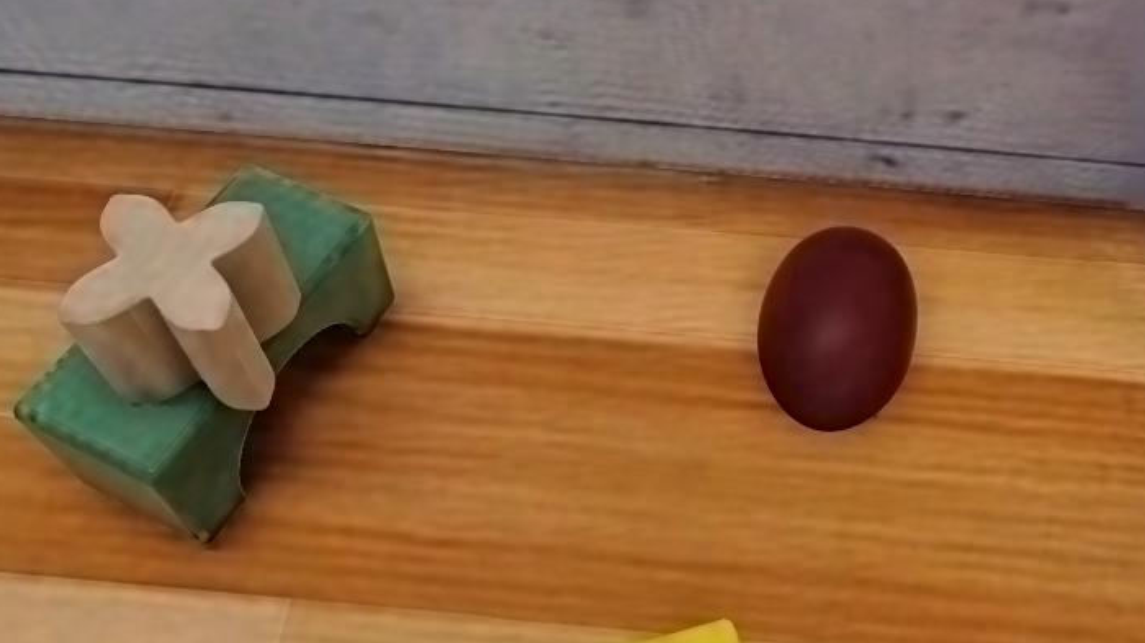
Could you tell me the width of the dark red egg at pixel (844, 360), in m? 0.032 meters
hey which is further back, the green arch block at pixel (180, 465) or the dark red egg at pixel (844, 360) the dark red egg
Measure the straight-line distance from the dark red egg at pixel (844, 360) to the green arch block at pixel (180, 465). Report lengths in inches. 4.7 inches
